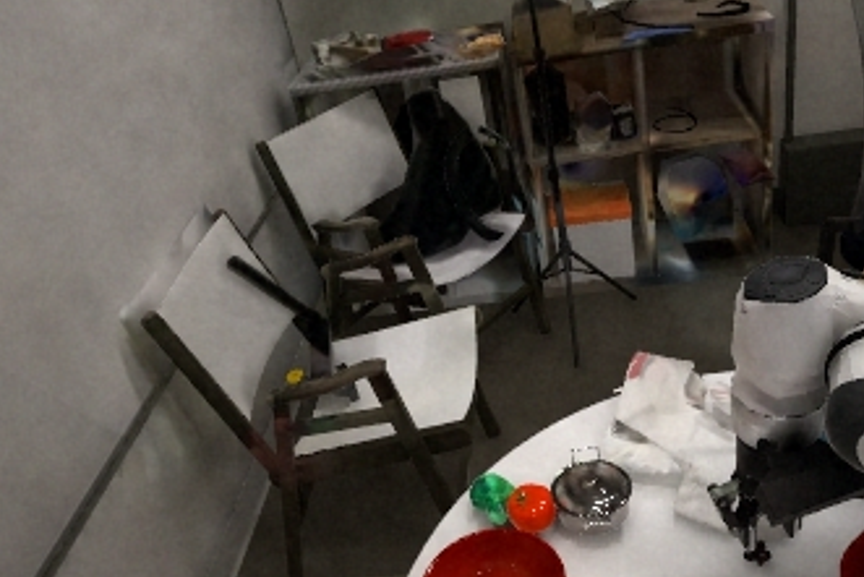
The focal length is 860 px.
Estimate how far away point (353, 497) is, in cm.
222.9
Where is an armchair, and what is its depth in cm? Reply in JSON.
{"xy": [434, 390], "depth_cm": 191.7}
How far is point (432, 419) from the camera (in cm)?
178.3
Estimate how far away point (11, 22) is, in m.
1.456
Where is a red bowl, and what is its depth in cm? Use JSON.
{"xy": [489, 573], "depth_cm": 100.0}
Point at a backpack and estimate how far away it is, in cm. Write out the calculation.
Location: (439, 176)
Opposite edges: (435, 255), (466, 120)
Apparent size = √((466 - 435)² + (255 - 120)²) = 139 px
Physical size ≈ 39.0 cm
Depth = focal length × physical size / apparent size = 860 × 39.0 / 139 = 241.3 cm
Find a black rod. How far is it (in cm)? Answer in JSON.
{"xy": [322, 340], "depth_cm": 205.9}
